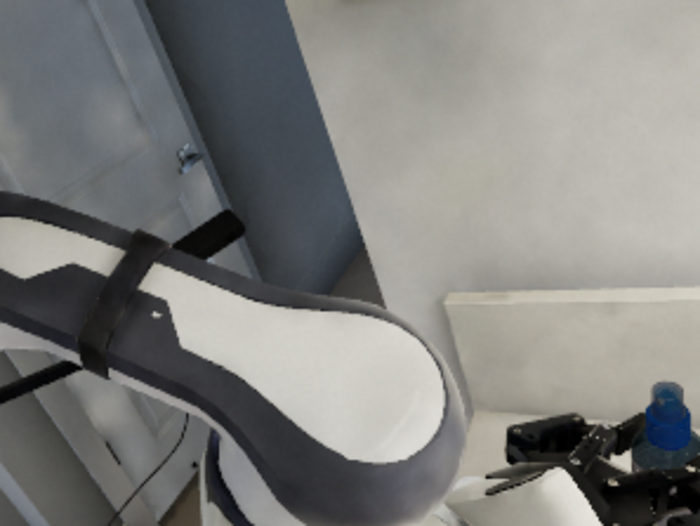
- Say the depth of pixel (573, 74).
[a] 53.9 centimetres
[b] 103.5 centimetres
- a
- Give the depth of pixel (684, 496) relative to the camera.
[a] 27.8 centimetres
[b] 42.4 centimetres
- b
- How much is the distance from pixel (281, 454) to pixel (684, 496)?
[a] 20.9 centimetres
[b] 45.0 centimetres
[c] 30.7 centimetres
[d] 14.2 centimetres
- c
